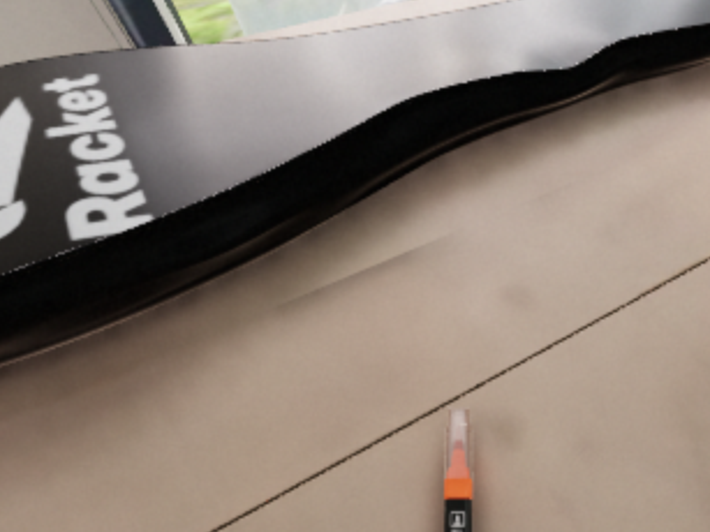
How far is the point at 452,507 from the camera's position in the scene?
13.7 centimetres

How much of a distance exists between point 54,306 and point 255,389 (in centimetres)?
8.4

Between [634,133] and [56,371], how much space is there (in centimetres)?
35.7

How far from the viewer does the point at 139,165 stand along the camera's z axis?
0.249m

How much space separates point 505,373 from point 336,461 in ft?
0.265

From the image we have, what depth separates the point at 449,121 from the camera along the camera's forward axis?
272 millimetres

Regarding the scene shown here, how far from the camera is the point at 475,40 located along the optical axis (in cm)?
31.6

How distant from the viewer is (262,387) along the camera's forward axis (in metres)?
0.204

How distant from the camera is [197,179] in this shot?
237 mm

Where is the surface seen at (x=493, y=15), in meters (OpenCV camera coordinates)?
(0.116, -0.185, 0.340)

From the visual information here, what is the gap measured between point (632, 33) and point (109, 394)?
1.258 feet

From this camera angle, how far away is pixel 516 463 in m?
0.151

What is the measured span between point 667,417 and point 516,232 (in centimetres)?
12.6

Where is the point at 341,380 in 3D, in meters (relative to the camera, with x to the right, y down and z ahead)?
(0.000, 0.054, 0.196)

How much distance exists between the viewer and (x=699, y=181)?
9.10 inches

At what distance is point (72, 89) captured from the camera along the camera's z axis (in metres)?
0.314

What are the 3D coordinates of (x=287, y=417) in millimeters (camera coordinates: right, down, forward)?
(-23, 67, 190)
